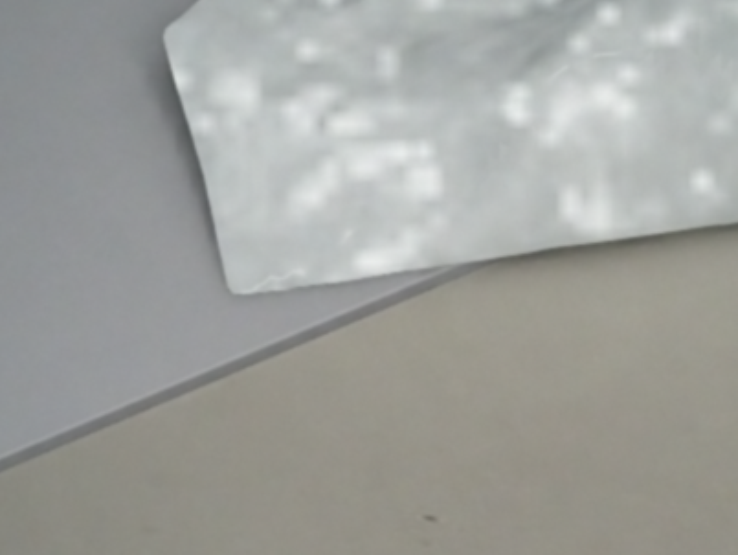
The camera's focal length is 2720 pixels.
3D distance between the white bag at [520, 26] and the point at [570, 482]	20.1 cm
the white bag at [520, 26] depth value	111.0 cm
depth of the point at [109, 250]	110.9 cm
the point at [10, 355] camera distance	107.4 cm
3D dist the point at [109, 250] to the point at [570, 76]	20.0 cm
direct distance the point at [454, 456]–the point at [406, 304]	8.0 cm
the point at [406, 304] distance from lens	108.4 cm
